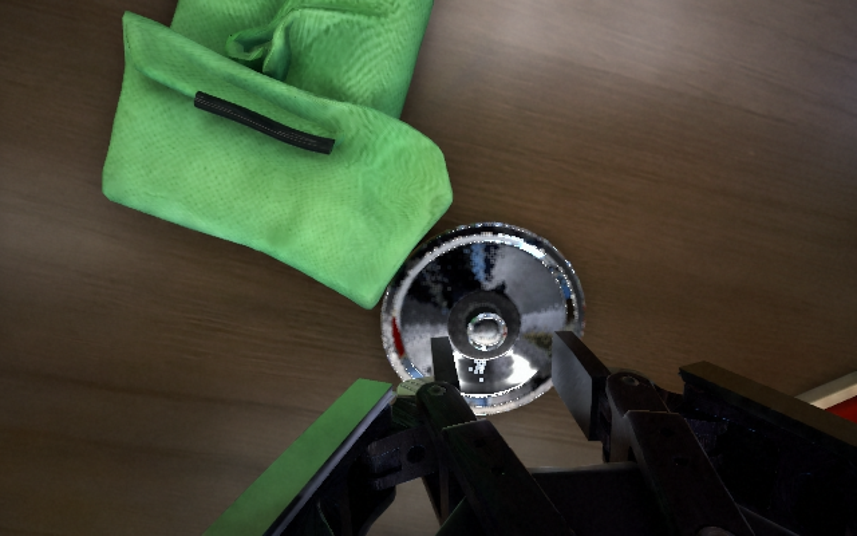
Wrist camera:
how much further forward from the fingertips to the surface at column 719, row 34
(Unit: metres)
Something like 0.044 m.
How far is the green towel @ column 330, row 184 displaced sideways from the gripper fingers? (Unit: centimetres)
Best guess: 6.5 cm left.
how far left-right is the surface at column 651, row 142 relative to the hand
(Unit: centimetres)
About 7.3 cm right, I think.
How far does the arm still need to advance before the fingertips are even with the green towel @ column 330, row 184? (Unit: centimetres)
Something like 2.3 cm.
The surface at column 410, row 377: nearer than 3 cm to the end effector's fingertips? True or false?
False
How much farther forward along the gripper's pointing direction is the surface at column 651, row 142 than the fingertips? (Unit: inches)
Still 1.8 in.
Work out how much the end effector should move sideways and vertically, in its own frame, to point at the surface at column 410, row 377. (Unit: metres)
Move the gripper 0.035 m left and 0.031 m down.
